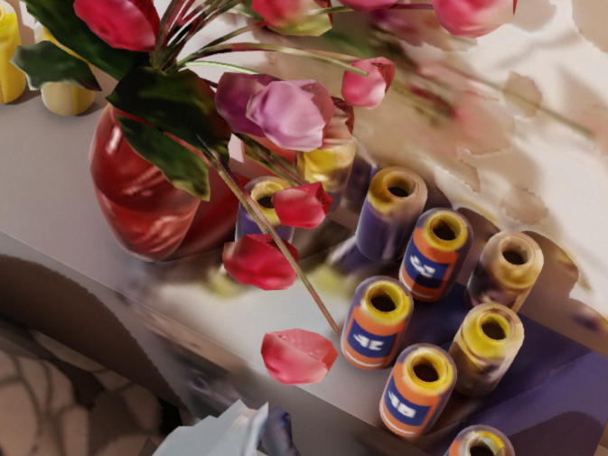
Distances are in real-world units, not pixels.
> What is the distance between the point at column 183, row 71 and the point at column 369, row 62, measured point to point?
My estimate is 8.0 centimetres.
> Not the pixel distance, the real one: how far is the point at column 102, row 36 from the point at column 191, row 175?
Somewhere around 8.7 centimetres.
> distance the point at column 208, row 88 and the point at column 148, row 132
Looks like 5.4 centimetres.
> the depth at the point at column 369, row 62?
It's about 52.9 centimetres away.
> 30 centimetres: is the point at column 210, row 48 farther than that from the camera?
yes
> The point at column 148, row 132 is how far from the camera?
Approximately 57.5 centimetres.
